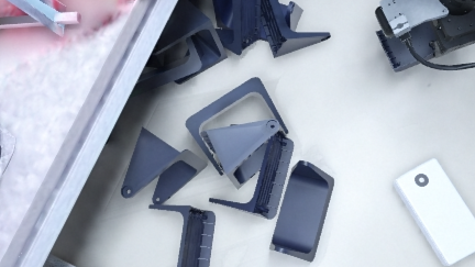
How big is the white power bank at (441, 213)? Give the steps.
Real size ≈ 14.9 cm
Edges: (413, 168), (468, 255)
Size in pixels = sqrt((468 - 413)^2 + (255 - 168)^2) = 103 px
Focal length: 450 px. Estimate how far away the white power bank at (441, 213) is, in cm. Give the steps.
Depth = focal length * real size / size in pixels = 450 * 14.9 / 103 = 65.1 cm
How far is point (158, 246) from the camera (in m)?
0.736
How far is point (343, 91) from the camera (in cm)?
75.0
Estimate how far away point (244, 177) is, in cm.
72.9
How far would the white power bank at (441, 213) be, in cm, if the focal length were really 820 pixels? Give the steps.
Depth = focal length * real size / size in pixels = 820 * 14.9 / 103 = 118.6 cm
